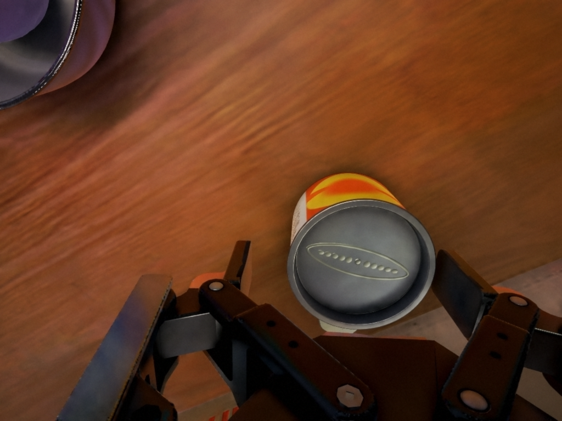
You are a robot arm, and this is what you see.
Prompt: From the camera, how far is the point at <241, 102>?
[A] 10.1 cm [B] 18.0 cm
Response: B

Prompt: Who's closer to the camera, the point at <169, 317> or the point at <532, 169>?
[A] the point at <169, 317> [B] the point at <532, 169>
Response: A

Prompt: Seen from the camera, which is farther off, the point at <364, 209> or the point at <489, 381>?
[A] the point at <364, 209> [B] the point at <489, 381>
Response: A

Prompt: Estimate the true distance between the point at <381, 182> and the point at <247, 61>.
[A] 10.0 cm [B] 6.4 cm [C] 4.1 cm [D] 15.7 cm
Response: A

